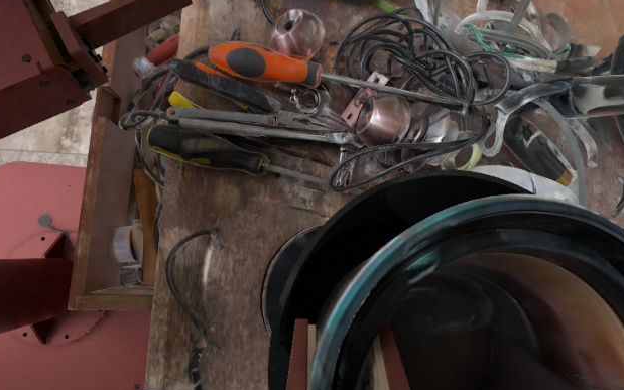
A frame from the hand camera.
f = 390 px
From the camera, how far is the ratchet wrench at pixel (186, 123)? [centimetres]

approx. 35.4 centimetres

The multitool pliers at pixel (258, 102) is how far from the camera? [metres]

approx. 0.373 metres

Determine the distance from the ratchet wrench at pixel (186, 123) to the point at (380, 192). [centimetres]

approx. 26.6 centimetres

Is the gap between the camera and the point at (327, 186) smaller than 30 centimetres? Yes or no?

no

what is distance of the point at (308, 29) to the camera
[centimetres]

approx. 36.5 centimetres

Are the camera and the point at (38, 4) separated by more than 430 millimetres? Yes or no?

no

